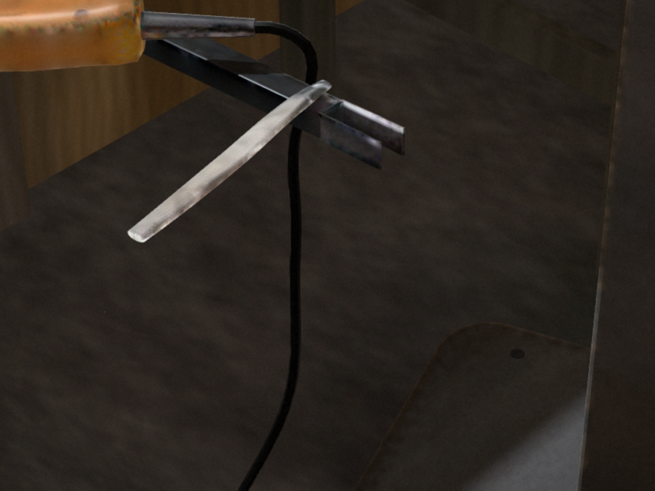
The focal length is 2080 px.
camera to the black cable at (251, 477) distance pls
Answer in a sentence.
Its depth is about 1.38 m.

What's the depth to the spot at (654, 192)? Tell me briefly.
Close to 1.21 m.

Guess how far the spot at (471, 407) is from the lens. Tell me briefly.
Approximately 1.66 m.

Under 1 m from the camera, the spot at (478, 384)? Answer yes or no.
no

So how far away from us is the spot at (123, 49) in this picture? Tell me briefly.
Close to 1.13 m.

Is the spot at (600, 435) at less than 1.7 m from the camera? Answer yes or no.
yes

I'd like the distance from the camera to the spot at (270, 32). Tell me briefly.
Close to 1.13 m.

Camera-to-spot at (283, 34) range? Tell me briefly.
1.13 m or so.

